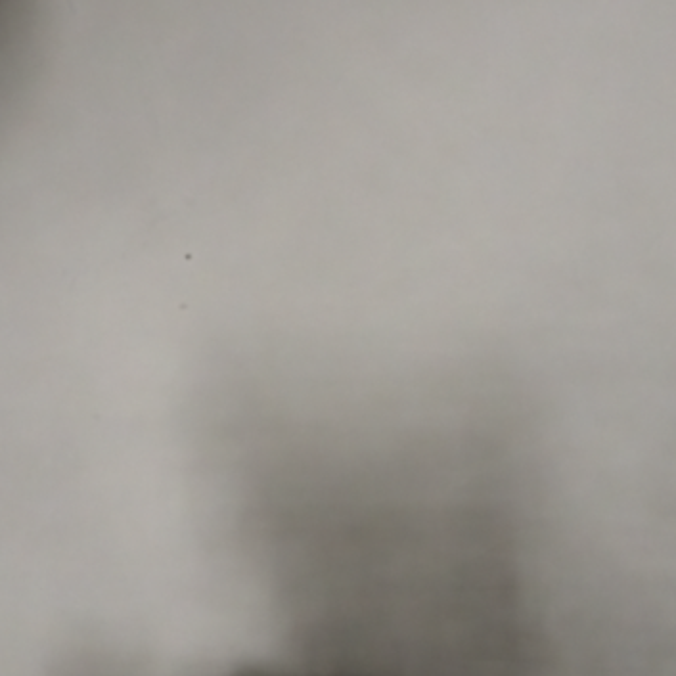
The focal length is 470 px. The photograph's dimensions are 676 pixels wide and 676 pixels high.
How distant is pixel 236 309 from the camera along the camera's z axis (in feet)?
0.36

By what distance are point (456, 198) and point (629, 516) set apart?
0.277 ft

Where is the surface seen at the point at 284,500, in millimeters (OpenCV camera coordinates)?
(-13, 39, 105)

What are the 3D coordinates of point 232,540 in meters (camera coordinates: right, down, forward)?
(-0.025, 0.048, 0.101)

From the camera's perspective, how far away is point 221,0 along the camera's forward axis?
0.400 feet

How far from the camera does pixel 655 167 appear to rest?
0.13m

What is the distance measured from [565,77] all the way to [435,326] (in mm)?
64

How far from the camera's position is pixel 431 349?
0.12 meters

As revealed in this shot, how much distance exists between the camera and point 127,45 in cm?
11.7

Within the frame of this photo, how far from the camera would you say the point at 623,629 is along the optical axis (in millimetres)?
111

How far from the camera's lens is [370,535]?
10.6 cm

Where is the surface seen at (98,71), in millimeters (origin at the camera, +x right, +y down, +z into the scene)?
(-56, -59, 115)

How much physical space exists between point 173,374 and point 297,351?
2.9 cm

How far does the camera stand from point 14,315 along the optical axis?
4.05 inches

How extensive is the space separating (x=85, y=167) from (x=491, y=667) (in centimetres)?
15.0

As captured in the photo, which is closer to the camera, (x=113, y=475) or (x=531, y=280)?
(x=113, y=475)

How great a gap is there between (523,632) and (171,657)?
0.08 metres

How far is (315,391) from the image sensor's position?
110mm

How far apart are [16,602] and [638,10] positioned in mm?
198
